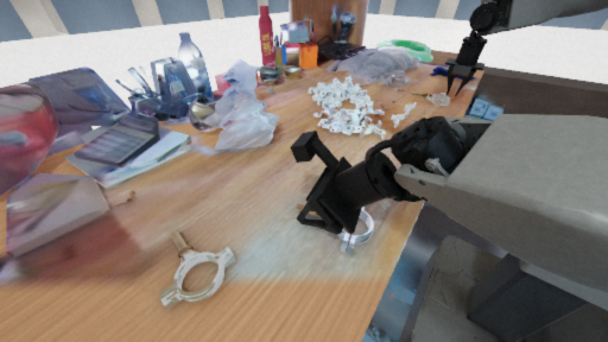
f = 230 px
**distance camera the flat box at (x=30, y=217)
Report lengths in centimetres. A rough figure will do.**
Roughly 37 cm

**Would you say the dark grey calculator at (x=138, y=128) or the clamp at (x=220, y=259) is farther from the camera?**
The dark grey calculator

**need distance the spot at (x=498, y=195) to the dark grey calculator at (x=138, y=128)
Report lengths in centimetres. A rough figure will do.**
Roughly 66 cm

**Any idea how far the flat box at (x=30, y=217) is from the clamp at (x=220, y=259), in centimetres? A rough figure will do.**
Roughly 33 cm

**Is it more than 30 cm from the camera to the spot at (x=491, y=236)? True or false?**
False

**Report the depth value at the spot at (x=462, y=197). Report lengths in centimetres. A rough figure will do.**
Roughly 19 cm

